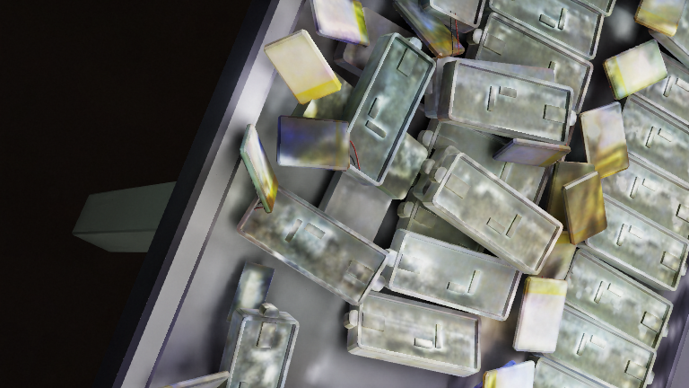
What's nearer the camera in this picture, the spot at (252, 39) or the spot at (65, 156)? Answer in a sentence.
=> Between the spot at (252, 39) and the spot at (65, 156), the one that comes first in depth is the spot at (252, 39).
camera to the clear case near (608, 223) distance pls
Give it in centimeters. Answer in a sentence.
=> The range from the camera to the clear case near (608, 223) is 60.1 cm.
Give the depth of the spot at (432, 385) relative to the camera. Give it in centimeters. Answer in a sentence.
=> The spot at (432, 385) sits 57.4 cm from the camera.
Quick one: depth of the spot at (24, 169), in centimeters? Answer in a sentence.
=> The camera is separated from the spot at (24, 169) by 117.0 cm.
